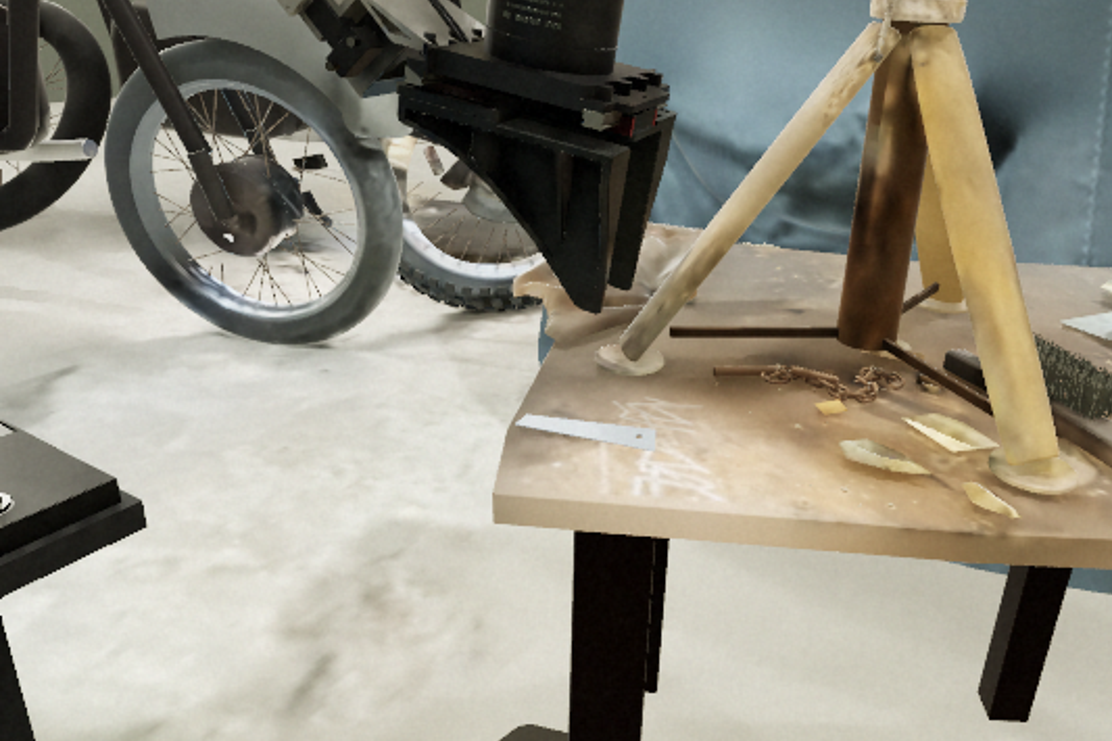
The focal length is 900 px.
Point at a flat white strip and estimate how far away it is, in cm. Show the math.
Position in the image: (570, 426)
Endpoints: (515, 423), (654, 440)
Span in the image = sqrt((654 - 515)^2 + (440 - 423)^2) = 140 px
True span ≈ 7.0 cm
Depth = focal length * true span / span in the image = 900 * 7.0 / 140 = 45.0 cm
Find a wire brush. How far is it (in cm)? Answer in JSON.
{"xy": [1085, 420], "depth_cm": 47.4}
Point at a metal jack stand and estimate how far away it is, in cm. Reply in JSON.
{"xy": [902, 145], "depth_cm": 49.2}
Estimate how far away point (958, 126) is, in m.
0.459
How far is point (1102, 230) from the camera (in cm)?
86.8
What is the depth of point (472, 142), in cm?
38.5
